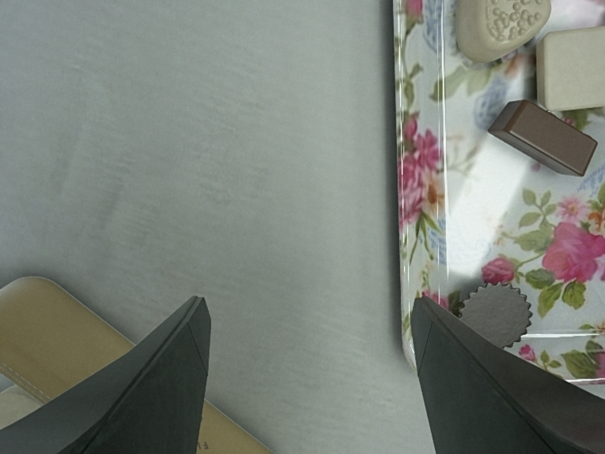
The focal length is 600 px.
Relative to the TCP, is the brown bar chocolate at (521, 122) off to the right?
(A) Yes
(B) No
A
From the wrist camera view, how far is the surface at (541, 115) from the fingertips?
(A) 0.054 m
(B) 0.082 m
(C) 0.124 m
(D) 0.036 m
C
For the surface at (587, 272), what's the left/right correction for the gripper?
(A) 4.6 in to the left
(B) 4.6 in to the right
B
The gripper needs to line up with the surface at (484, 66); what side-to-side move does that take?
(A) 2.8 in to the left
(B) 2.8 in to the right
B
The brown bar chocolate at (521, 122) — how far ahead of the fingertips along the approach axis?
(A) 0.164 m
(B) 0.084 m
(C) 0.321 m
B
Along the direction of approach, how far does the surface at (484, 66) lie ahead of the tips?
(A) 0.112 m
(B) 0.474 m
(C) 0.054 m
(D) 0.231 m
A
